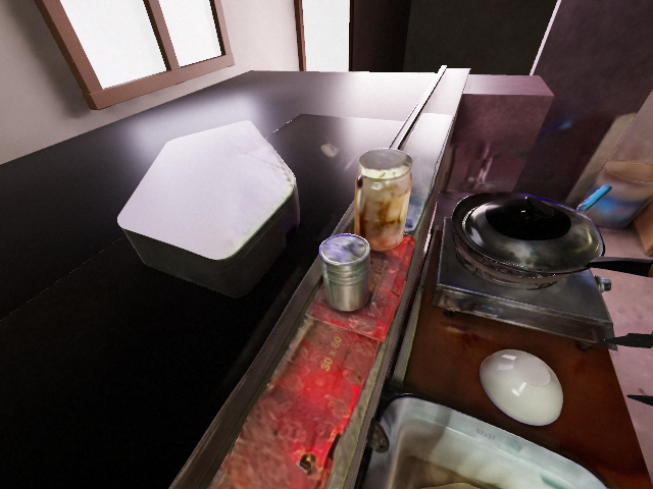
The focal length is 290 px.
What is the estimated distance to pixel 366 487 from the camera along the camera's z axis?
476mm

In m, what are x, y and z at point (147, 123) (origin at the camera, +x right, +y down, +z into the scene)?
(-0.624, -0.421, 0.958)

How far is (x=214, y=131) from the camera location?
1.959ft

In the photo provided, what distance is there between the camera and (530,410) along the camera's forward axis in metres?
0.562

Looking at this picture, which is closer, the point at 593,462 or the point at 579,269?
the point at 593,462

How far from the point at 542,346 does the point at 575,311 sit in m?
0.113

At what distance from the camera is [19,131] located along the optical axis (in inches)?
30.30

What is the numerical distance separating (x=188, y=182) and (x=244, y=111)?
0.695 m

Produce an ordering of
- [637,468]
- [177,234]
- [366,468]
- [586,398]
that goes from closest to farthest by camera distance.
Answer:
[177,234]
[366,468]
[637,468]
[586,398]

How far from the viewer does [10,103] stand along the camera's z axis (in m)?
0.739

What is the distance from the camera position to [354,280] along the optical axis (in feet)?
0.989

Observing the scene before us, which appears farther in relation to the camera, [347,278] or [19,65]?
[19,65]

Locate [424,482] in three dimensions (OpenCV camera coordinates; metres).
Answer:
(0.197, 0.485, 0.603)

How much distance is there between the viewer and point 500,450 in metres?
0.520

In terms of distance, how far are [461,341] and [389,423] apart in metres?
0.282

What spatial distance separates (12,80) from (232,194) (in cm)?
88.5

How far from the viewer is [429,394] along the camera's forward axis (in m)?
0.619
